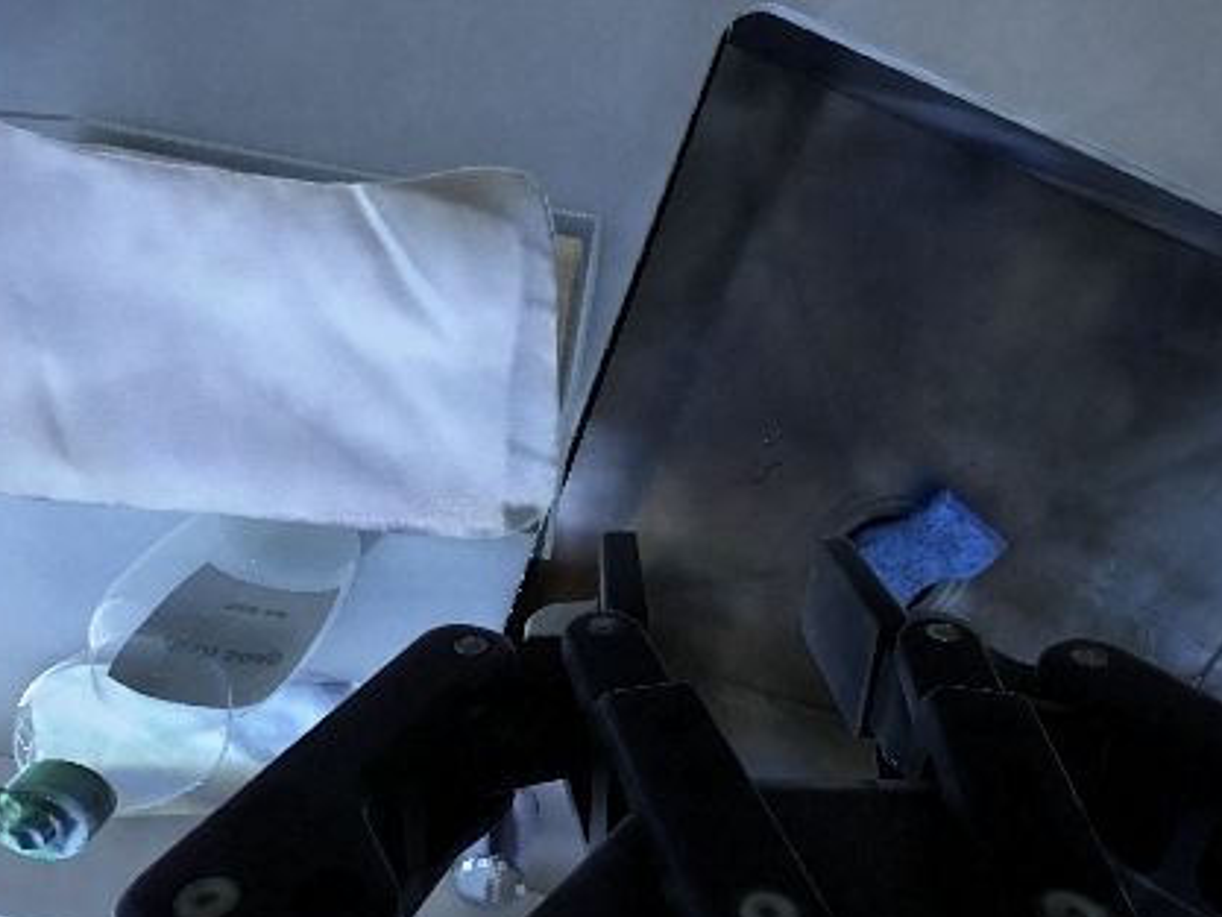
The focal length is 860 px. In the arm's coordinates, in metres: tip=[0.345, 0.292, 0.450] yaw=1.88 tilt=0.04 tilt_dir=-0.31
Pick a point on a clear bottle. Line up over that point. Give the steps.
Clear bottle: pixel (145, 725)
Where the gripper would land: (635, 279)
Offset right in the picture ≈ -0.169 m
Offset up in the picture ≈ -0.102 m
Picture right, in the arm's axes = (cos(yaw), sin(yaw)) = (cos(1.88), sin(1.88)) = (-0.304, 0.953)
Picture up, in the arm's axes = (-sin(yaw), cos(yaw)) = (-0.953, -0.304)
Move = offset right · picture right + offset up · picture up = -0.169 · (-0.304, 0.953) + (-0.102) · (-0.953, -0.304) = (0.149, -0.130) m
Goal = tip + move = (0.345, 0.292) + (0.149, -0.130) = (0.494, 0.162) m
Length of the move = √(0.149² + (-0.130)²) = 0.198 m
Already lined up (within 0.02 m)? 0.198 ≥ 0.02, so no
